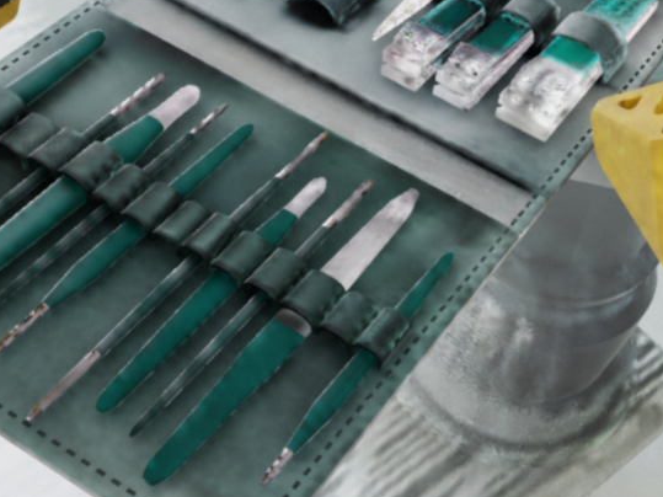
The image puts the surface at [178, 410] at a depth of 9.2 in.
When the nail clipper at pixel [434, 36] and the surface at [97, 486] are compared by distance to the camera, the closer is the surface at [97, 486].
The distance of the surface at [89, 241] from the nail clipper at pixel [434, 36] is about 4.1 in.
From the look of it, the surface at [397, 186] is 11.0 in from the camera.
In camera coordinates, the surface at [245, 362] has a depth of 9.4 in.
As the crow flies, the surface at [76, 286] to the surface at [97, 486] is 1.9 in.
